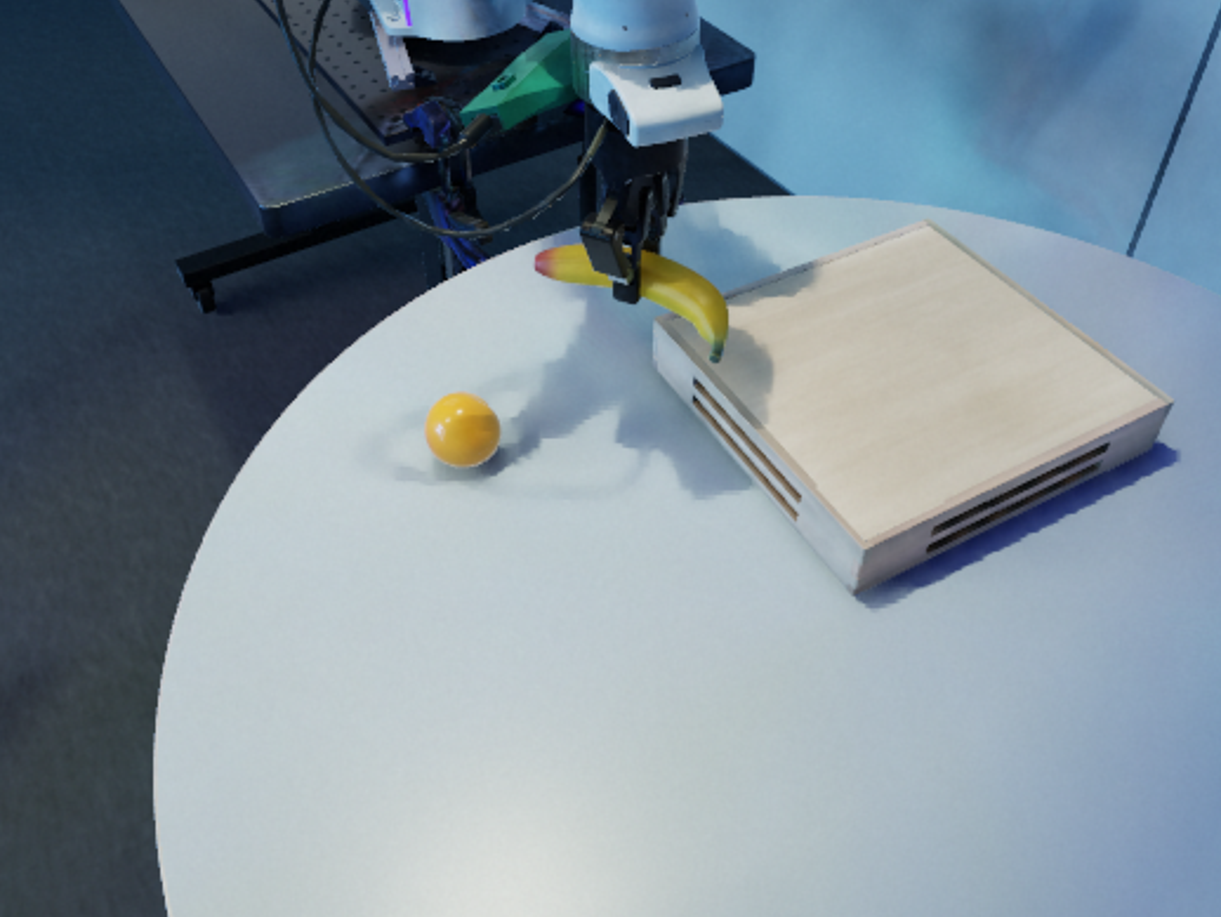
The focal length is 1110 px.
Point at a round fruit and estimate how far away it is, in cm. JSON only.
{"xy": [463, 432], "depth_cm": 85.1}
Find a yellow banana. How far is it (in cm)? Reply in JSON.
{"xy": [680, 291], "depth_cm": 85.6}
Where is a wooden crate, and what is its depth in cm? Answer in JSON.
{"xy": [929, 434], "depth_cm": 82.8}
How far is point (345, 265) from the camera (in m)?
2.338
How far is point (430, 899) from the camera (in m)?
0.638
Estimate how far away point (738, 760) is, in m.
0.697
